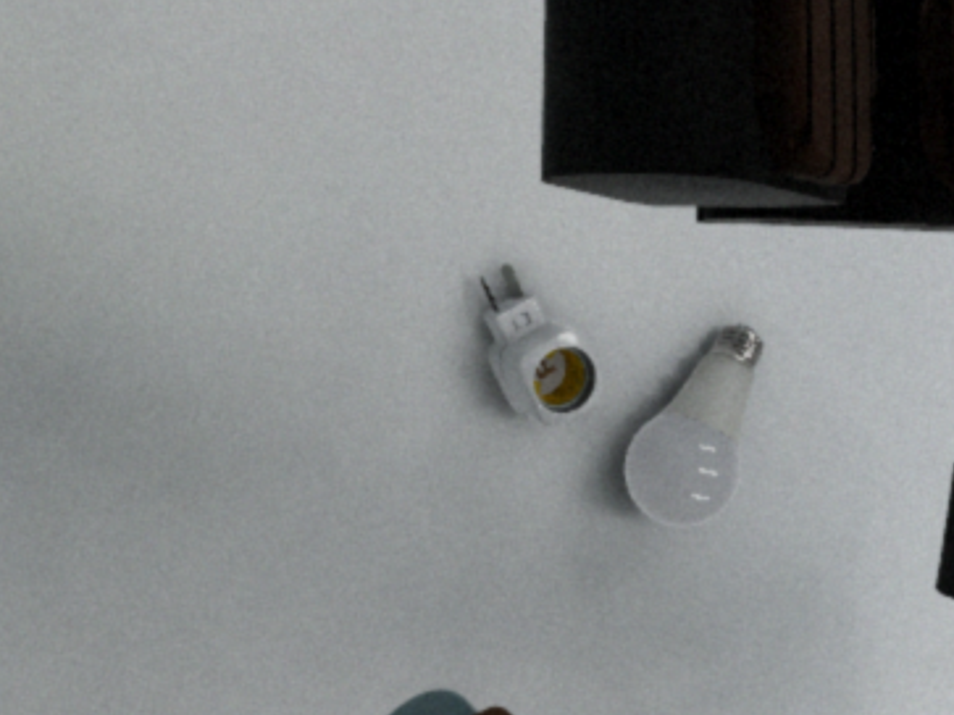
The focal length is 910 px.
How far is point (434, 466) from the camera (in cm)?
44.5
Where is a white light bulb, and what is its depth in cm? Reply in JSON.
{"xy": [692, 469], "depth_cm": 44.1}
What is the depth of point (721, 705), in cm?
55.3
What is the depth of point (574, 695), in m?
0.502
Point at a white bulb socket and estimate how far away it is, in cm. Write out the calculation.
Position in the image: (537, 379)
Edge pixels: (486, 310), (585, 409)
Size in pixels = √((585 − 486)² + (409 − 310)²) = 140 px
Real size ≈ 6.7 cm
Distance from the camera = focal length × real size / size in pixels = 910 × 6.7 / 140 = 43.5 cm
